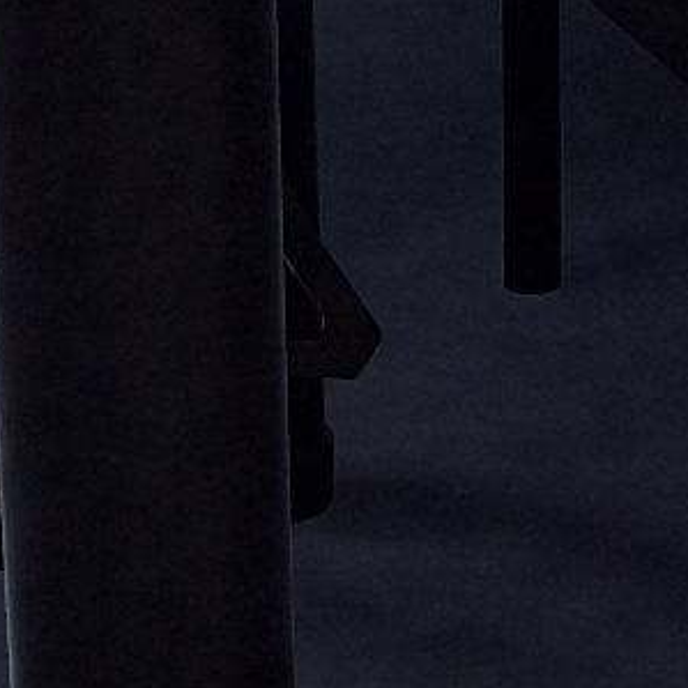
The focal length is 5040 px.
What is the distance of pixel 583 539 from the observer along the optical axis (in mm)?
2135

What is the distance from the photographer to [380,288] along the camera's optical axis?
2.372 m

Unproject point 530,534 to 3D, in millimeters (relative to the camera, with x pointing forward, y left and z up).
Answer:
(2139, -79, -81)

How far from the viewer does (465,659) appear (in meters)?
2.041

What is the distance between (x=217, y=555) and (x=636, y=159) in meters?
1.669

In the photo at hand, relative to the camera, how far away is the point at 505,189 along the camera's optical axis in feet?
7.706

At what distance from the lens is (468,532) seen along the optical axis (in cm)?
214.2

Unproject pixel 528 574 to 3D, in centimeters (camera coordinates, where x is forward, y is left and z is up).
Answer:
(210.7, -7.7, -9.6)

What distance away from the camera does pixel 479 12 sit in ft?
8.836

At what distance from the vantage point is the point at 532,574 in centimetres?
210.7

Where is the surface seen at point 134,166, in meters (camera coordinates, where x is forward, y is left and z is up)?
(0.817, 0.034, 0.029)

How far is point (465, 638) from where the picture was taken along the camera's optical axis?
205.7cm

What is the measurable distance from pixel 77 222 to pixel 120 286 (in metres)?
0.013

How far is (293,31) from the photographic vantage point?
6.777 feet
